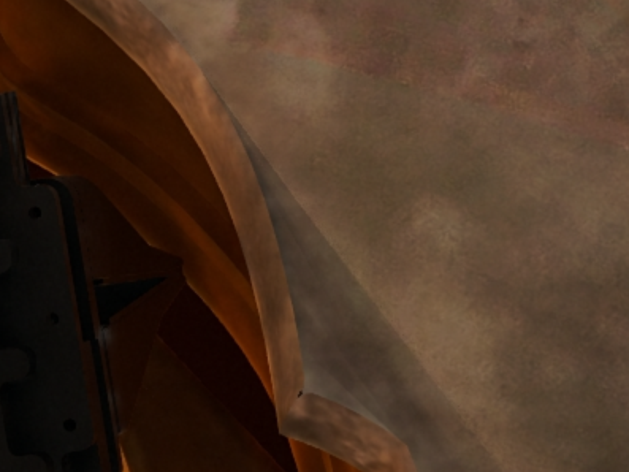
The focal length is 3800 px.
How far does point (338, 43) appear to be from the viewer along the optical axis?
0.716 metres

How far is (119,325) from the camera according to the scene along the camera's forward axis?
736 mm

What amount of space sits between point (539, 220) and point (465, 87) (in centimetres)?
3.0

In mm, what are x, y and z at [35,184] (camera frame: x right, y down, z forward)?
(-53, -10, 716)

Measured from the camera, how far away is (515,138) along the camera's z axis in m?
0.710

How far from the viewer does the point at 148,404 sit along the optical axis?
0.839 metres

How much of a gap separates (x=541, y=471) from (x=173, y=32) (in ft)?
0.357

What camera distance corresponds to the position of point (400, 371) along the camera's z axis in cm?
69.4

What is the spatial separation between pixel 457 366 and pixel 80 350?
70mm

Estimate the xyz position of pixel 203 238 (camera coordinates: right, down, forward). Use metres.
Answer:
(-0.023, 0.001, 0.802)

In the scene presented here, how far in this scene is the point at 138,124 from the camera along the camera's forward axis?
0.793 meters

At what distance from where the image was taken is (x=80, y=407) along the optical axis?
0.706 meters

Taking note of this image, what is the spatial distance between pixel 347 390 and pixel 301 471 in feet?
0.364

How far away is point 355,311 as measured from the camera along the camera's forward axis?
2.289 ft

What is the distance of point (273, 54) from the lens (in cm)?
71.4

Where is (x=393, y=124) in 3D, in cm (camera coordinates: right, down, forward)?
(1.5, -2.1, 71.0)
